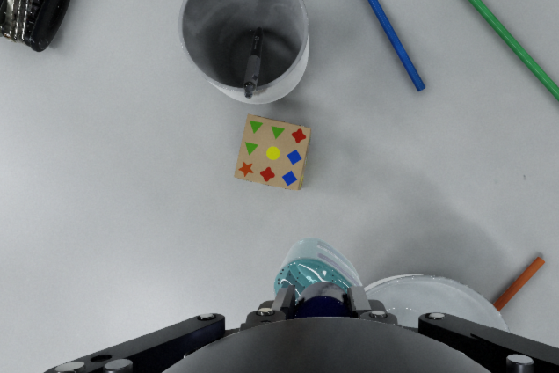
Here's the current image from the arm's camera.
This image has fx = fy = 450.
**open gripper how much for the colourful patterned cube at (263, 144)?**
Something like 5.4 centimetres.

